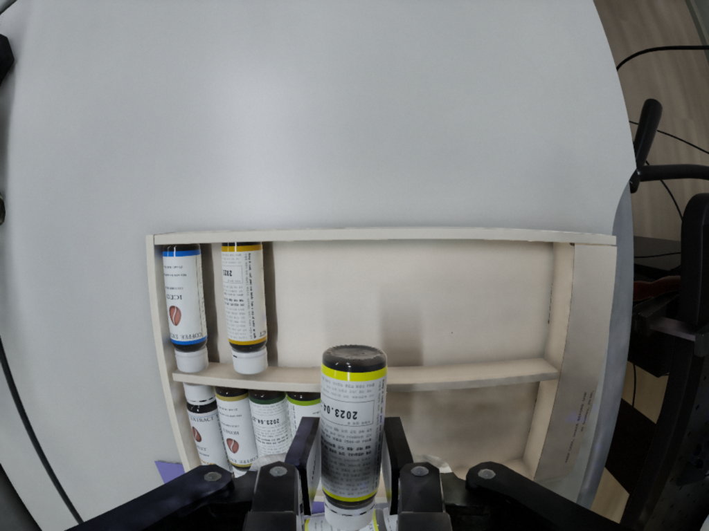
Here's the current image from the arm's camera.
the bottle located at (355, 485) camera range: 11 cm.
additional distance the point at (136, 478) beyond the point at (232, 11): 5 cm.
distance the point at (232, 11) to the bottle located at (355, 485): 28 cm.
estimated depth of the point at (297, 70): 19 cm.
